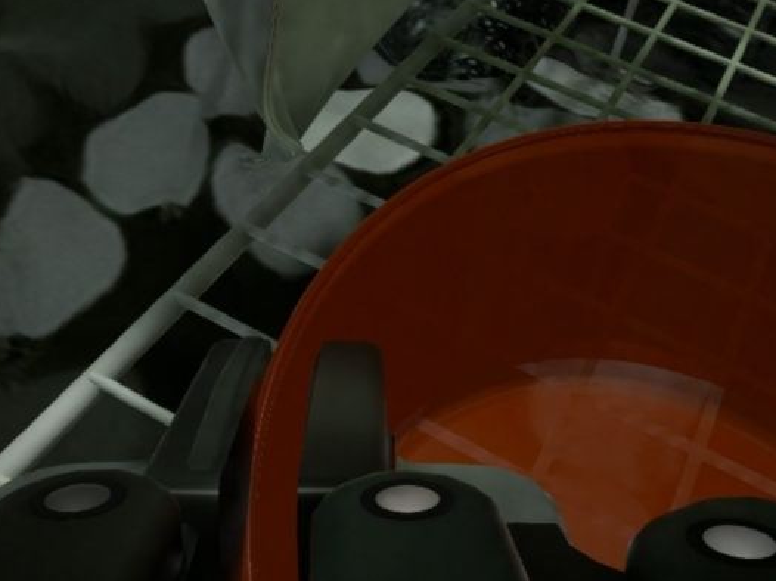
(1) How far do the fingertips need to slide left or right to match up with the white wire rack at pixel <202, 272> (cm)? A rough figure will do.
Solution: 3cm left
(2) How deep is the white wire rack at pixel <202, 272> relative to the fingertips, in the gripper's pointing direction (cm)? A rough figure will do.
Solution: 10cm
